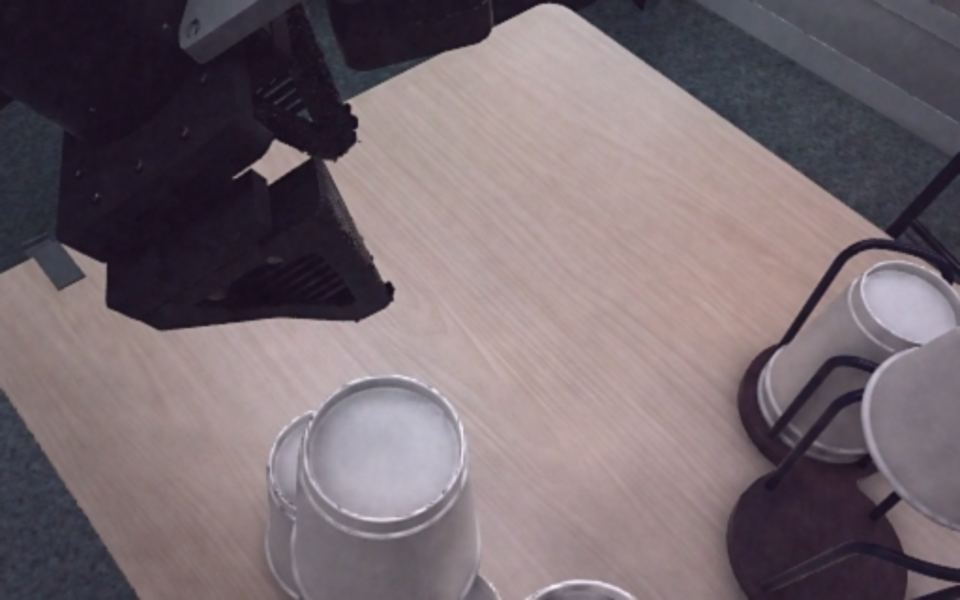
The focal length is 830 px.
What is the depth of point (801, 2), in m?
1.759
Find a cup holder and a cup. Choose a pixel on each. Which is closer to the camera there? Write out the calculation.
Cup holder: pixel (794, 550), depth ≈ 50.3 cm
Cup: pixel (364, 514), depth ≈ 29.0 cm
Compare the depths: 29.0 < 50.3
Closer to the camera: cup
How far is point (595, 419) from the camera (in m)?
0.560
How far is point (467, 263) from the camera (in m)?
0.628
